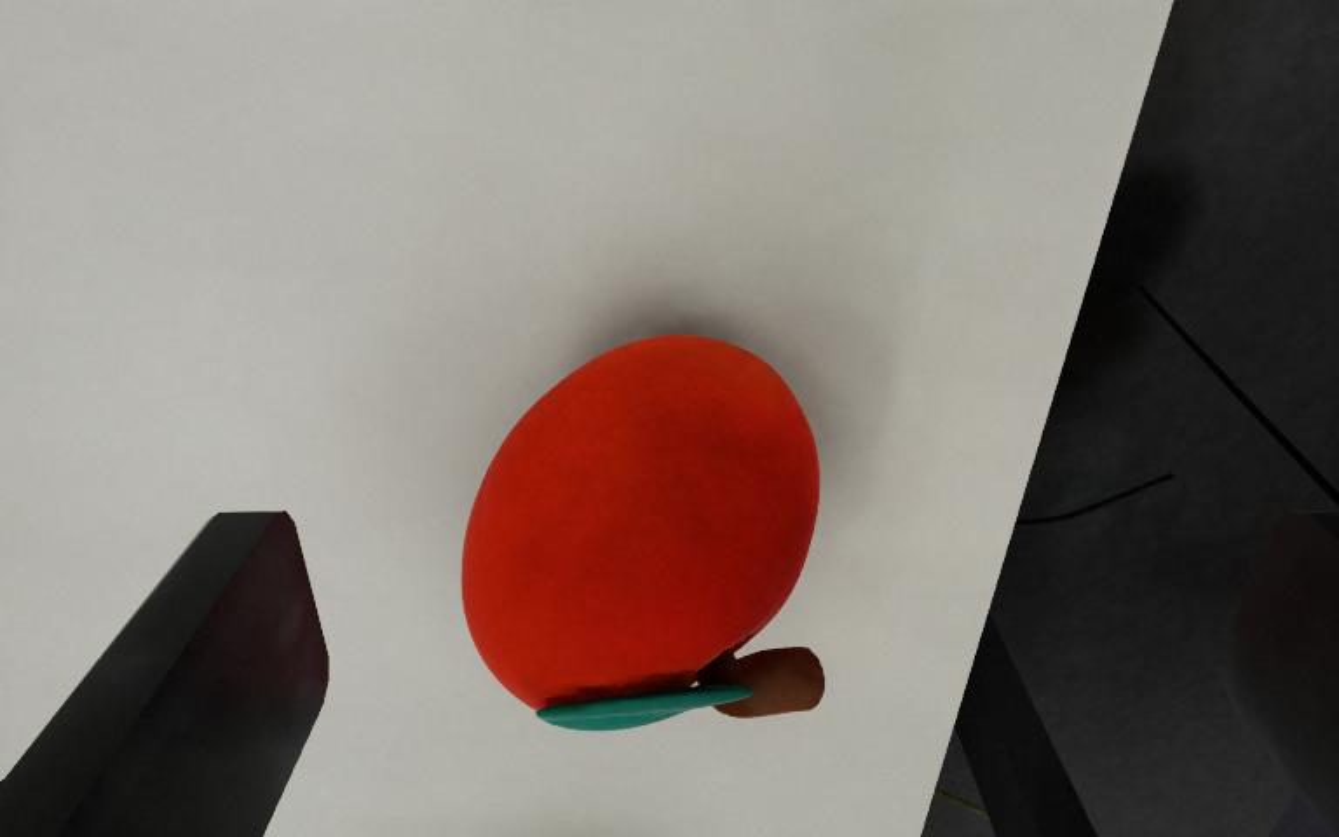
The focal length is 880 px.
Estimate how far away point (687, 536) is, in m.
0.148
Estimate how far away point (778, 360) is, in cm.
20.0
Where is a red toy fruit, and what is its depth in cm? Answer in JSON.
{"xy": [583, 593], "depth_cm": 14.7}
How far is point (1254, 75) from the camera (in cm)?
91.1
